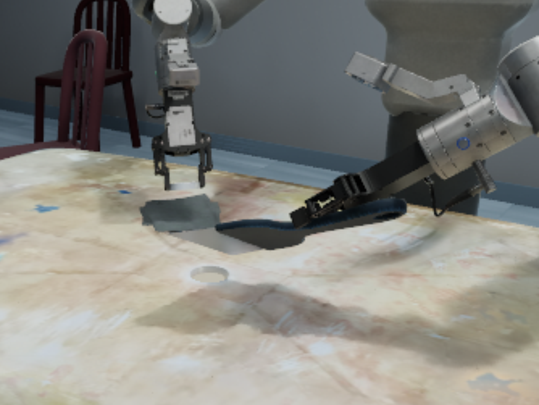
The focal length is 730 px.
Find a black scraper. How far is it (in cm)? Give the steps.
Pixel: (238, 239)
Endpoints: (198, 243), (406, 212)
Span in the image = √((406 - 198)² + (243 - 212)²) = 210 px
Real span ≈ 23.1 cm
Distance = focal length × real span / span in the image = 730 × 23.1 / 210 = 80.3 cm
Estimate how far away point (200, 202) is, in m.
1.185
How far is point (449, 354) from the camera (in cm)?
75.6
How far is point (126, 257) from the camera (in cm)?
100.4
